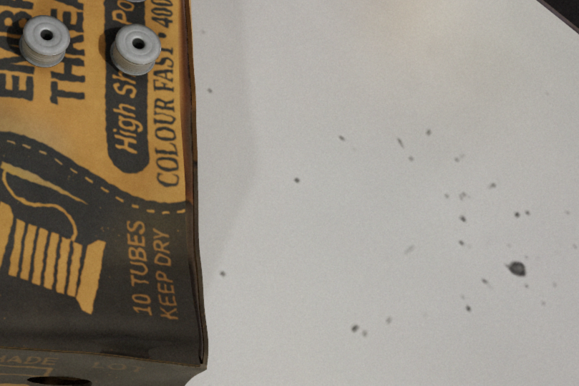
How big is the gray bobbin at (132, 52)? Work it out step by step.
Actual size ≈ 2.4 cm
Endpoints: (123, 72), (147, 26)
Size in the image = √((147 - 123)² + (72 - 26)²) = 52 px
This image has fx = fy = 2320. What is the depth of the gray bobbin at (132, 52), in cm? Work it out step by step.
Depth = focal length · actual size / size in the image = 2320 · 2.4 / 52 = 107.1 cm
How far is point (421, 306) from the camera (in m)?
1.162
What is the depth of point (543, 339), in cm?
116.8
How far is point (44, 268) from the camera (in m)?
1.012
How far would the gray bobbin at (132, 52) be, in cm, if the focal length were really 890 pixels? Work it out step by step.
Depth = focal length · actual size / size in the image = 890 · 2.4 / 52 = 41.1 cm
